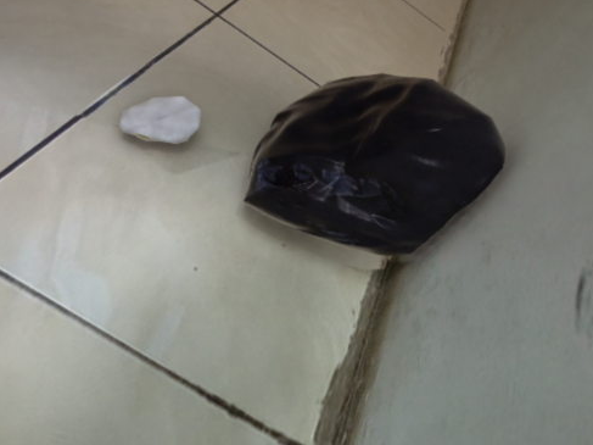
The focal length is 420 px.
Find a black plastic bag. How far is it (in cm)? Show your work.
Location: (357, 166)
Edge pixels: (336, 243), (419, 78)
Size in the image = sqrt((419 - 336)**2 + (243 - 78)**2) = 185 px
Real size ~ 15.9 cm
Depth = focal length * real size / size in the image = 420 * 15.9 / 185 = 36.1 cm
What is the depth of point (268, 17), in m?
0.59
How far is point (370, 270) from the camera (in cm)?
43.6
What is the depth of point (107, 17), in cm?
46.1
